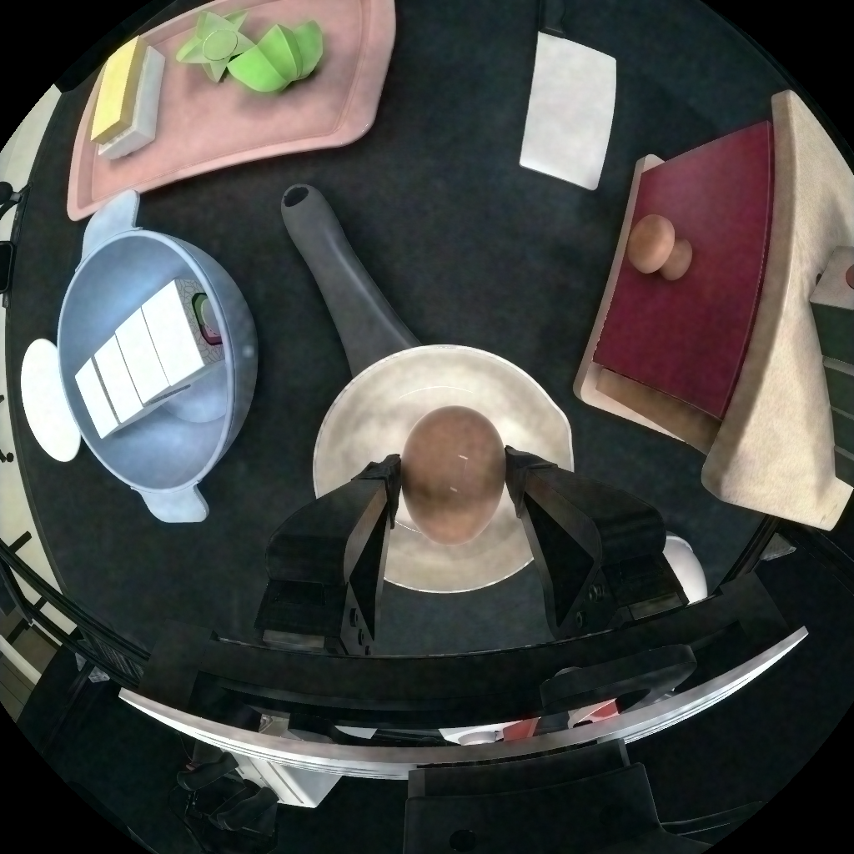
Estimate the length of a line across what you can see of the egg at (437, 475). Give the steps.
True size ≈ 4.0 cm
Edge pixels: (400, 475), (505, 475)
Apparent size = 505 - 400 = 105 px
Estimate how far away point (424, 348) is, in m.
0.137
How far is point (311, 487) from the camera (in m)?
0.190
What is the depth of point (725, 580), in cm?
24.1
